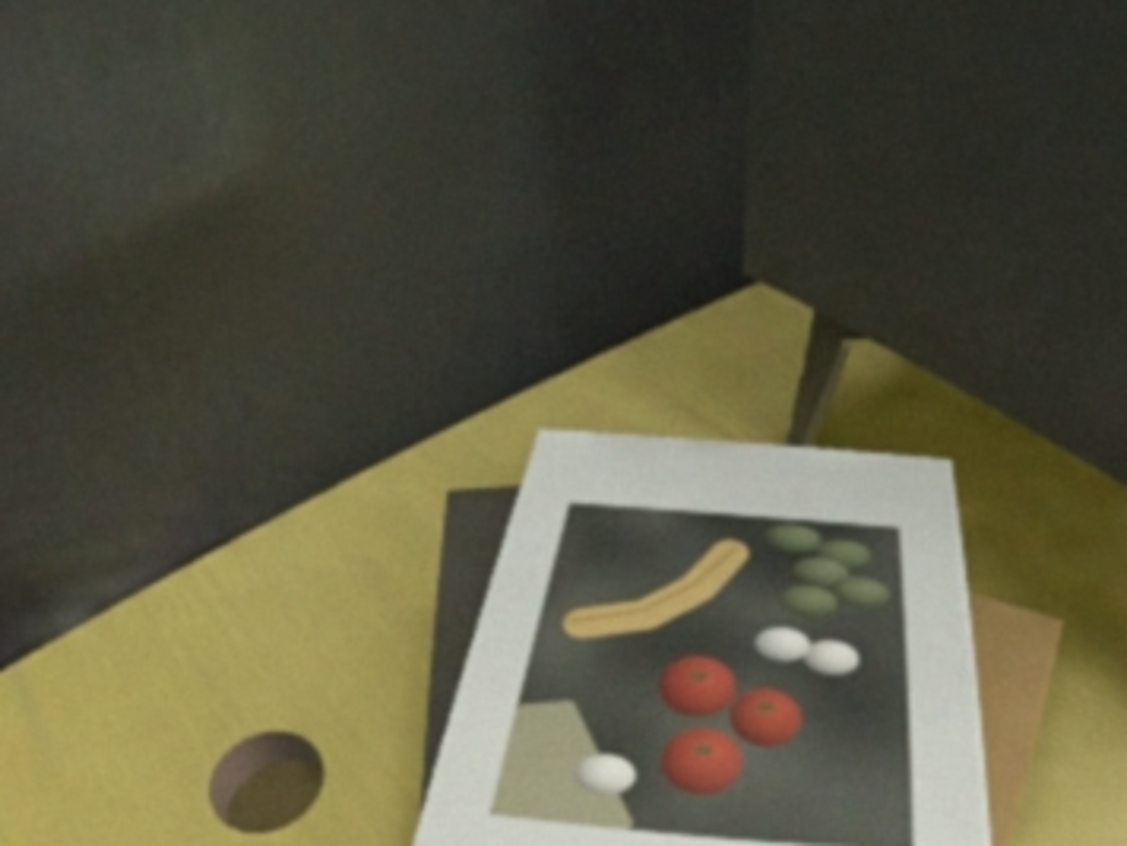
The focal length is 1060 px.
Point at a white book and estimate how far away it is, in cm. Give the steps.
Pixel: (761, 758)
Opposite edges: (430, 782), (987, 824)
Apparent size = √((987 − 430)² + (824 − 782)²) = 559 px
True size ≈ 16.7 cm
Distance from the camera = focal length × true size / apparent size = 1060 × 16.7 / 559 = 31.7 cm
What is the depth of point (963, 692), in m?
0.334
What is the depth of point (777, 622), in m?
0.356
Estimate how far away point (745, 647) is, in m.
0.348
